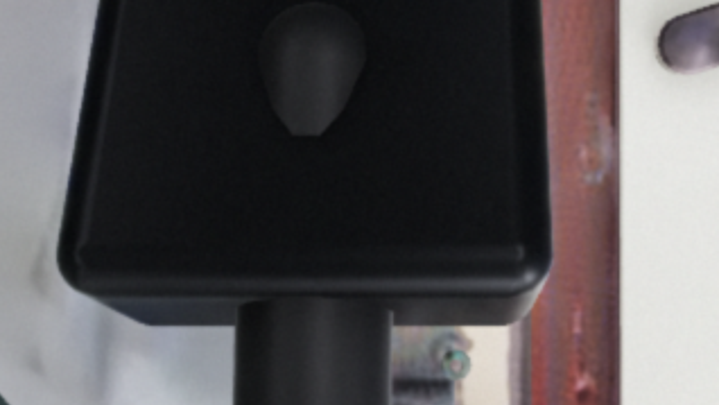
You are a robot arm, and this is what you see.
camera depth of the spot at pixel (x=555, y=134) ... 0.213 m
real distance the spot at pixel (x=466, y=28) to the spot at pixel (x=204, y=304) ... 0.033 m
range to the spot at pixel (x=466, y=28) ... 0.079 m
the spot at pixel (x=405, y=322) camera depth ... 0.089 m
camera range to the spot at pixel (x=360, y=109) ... 0.078 m
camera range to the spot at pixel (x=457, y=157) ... 0.076 m
